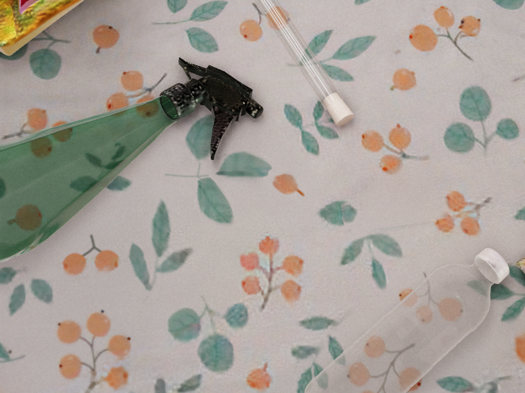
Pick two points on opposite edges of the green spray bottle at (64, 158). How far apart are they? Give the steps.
Actual span ≈ 7.6 cm
Endpoints: (40, 131), (97, 195)
Span in pixels = √((97 − 40)² + (195 − 131)²) = 86 px
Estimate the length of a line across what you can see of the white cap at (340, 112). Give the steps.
Actual span ≈ 2.5 cm
Endpoints: (332, 101), (347, 123)
Span in pixels = √((347 − 332)² + (123 − 101)²) = 27 px
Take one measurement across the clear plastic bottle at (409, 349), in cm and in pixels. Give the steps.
Actual span ≈ 6.2 cm
Endpoints: (381, 318), (429, 371)
Span in pixels = √((429 − 381)² + (371 − 318)²) = 72 px
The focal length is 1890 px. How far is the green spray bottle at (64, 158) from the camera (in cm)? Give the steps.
Distance = focal length × actual span / span in pixels = 1890 × 7.6 / 86 = 167.0 cm
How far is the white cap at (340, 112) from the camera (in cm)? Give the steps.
Distance = focal length × actual span / span in pixels = 1890 × 2.5 / 27 = 175.0 cm
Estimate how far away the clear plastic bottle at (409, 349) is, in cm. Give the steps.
Distance = focal length × actual span / span in pixels = 1890 × 6.2 / 72 = 162.8 cm
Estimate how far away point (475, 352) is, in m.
1.69
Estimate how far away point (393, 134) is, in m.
1.77
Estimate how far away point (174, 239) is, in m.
1.71
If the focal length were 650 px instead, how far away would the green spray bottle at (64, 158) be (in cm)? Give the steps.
Distance = focal length × actual span / span in pixels = 650 × 7.6 / 86 = 57.4 cm
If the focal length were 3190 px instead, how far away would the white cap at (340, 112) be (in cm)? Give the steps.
Distance = focal length × actual span / span in pixels = 3190 × 2.5 / 27 = 295.4 cm
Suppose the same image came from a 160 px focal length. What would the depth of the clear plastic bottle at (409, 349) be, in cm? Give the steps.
Distance = focal length × actual span / span in pixels = 160 × 6.2 / 72 = 13.8 cm
